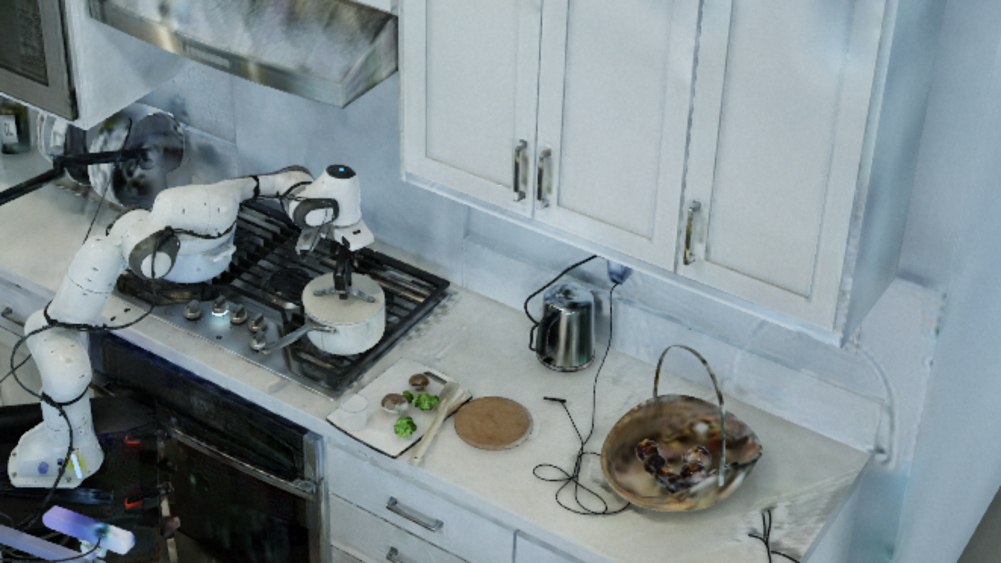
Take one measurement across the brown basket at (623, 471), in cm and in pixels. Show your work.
Actual size ~ 31.1 cm
Edges: (643, 506), (720, 392)
Size in the image = sqrt((720 - 643)**2 + (506 - 392)**2) = 138 px
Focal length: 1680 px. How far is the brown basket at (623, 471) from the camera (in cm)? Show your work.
Distance from the camera = focal length * actual size / size in the image = 1680 * 31.1 / 138 = 378.6 cm
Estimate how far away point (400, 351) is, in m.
4.206
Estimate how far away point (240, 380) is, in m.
4.111
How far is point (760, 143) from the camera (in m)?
3.326
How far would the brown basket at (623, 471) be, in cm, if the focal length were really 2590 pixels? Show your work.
Distance from the camera = focal length * actual size / size in the image = 2590 * 31.1 / 138 = 583.7 cm
